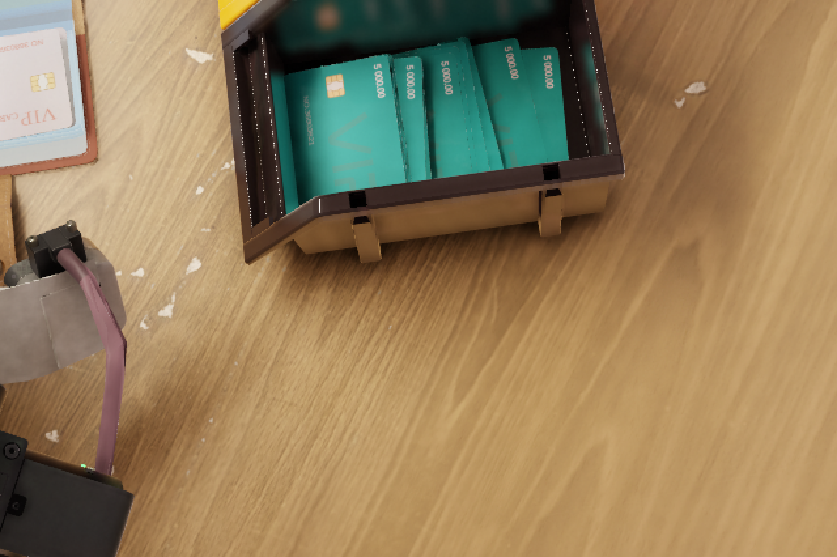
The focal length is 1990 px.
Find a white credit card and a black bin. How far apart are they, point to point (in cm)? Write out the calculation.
White credit card: at (1, 106), depth ≈ 97.3 cm
Black bin: at (394, 0), depth ≈ 95.2 cm
Difference in the image plane ≈ 20.1 cm
Depth difference = 97.3 - 95.2 = 2.1 cm
Total distance = √(difference in the image plane² + depth difference²) = √(20.1² + 2.1²) = 20.2 cm
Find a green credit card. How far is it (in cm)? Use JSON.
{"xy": [411, 76], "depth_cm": 98.5}
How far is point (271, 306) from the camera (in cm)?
95.6
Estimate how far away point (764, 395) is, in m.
0.951
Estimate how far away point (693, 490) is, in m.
0.933
